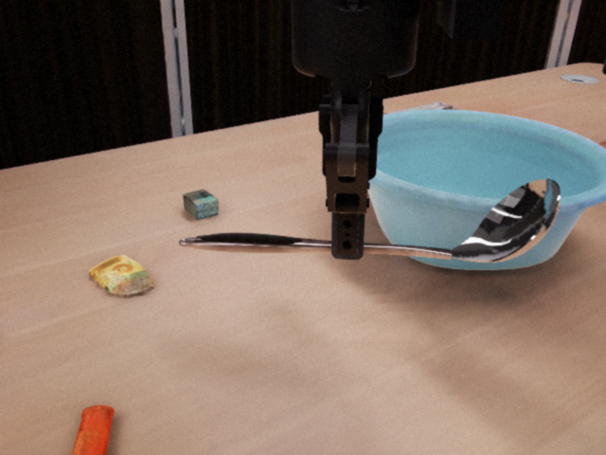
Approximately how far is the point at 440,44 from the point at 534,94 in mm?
515

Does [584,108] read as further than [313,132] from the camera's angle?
Yes

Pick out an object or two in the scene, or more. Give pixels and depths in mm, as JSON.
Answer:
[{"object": "small yellow wrapped candy", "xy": [131, 278], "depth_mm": 479}, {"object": "small dark green block", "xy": [204, 203], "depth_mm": 594}, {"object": "metal ladle", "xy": [525, 213], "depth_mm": 396}]

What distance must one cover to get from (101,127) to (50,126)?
0.097 m

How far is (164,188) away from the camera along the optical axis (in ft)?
2.204

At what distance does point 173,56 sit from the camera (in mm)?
1156

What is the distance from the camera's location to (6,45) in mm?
970

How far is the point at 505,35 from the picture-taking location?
150.5cm

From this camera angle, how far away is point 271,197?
65.3 cm

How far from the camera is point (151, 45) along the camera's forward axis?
1125 mm

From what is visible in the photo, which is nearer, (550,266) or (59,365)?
(59,365)

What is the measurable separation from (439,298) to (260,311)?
0.153m

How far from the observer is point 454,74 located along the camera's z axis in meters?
1.568

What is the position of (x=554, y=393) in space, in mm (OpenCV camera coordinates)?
(171, 113, 384)

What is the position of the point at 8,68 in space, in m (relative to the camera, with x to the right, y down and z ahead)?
(-0.514, -0.278, 0.987)

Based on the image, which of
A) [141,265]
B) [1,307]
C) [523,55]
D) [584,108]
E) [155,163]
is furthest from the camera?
[523,55]

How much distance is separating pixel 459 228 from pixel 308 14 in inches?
9.45

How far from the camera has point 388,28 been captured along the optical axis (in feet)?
1.003
